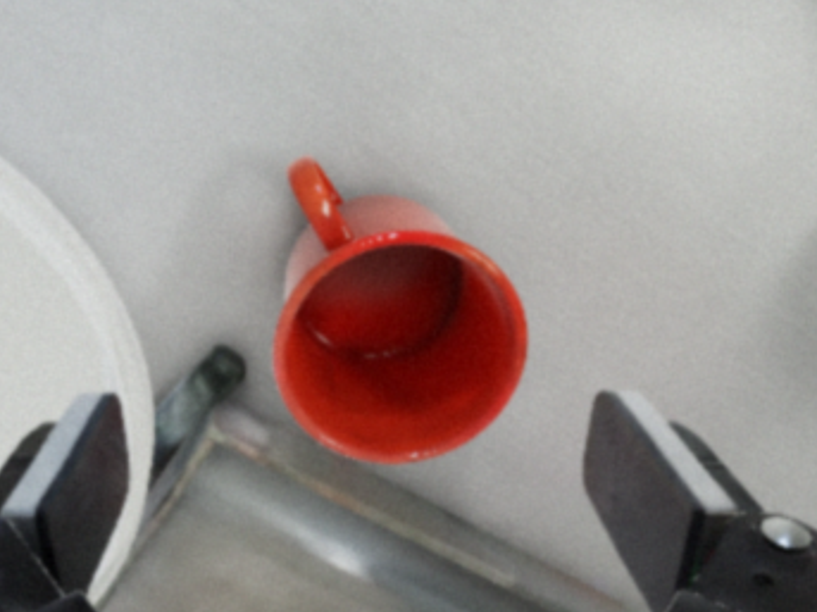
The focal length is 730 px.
Operator: would 100 millimeters of forward travel leave the gripper short of the red mug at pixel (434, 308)
Robot: yes
Operator: would 87 millimeters of forward travel leave the gripper short of the spot at pixel (763, 217)
Robot: yes
Operator: would 90 millimeters of forward travel leave the gripper short of the spot at pixel (303, 225)
Robot: yes
